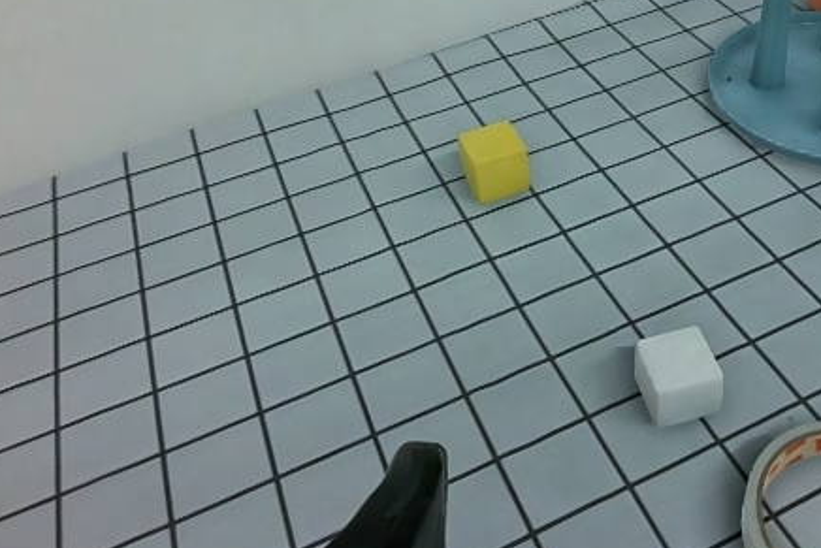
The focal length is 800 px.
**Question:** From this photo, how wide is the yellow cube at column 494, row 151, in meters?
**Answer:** approximately 0.041 meters

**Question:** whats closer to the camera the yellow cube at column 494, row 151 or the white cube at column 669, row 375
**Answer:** the white cube

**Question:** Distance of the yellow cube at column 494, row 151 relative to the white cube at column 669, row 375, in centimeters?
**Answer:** approximately 18.5 centimeters

